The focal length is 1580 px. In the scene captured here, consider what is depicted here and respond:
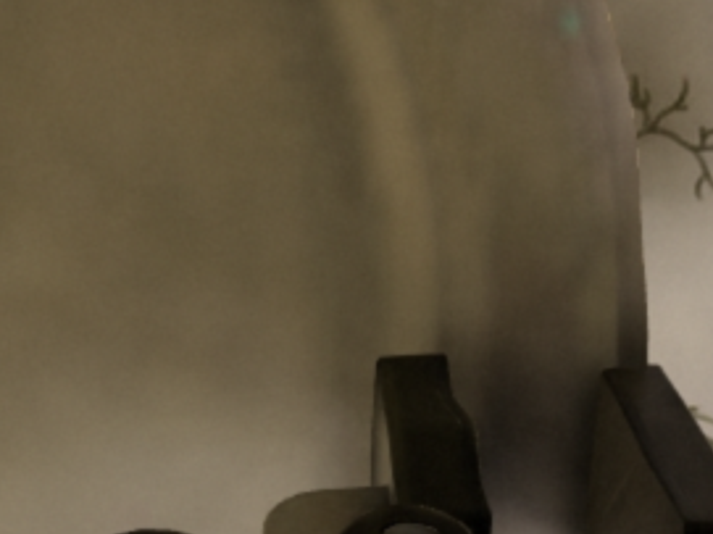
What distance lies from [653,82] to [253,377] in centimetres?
8.5

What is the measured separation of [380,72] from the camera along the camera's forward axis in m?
0.17

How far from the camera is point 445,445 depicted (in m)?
0.15

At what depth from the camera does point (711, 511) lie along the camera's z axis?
139 mm

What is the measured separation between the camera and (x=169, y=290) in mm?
196

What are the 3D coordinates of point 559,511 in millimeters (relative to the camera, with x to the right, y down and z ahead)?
(21, 26, 171)

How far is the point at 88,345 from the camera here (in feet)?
0.66

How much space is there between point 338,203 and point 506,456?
0.04 meters

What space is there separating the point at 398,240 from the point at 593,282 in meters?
0.03

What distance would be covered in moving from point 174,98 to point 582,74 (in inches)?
2.10

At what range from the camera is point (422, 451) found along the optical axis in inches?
5.77

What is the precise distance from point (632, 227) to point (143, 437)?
0.07 m

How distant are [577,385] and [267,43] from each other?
0.176 ft

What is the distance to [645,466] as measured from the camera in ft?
0.49

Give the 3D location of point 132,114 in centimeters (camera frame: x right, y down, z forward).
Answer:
(-2.7, -1.9, 19.1)

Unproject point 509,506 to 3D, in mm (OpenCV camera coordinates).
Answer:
(16, 26, 173)

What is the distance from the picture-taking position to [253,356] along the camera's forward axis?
196 millimetres

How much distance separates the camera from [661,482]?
144 mm
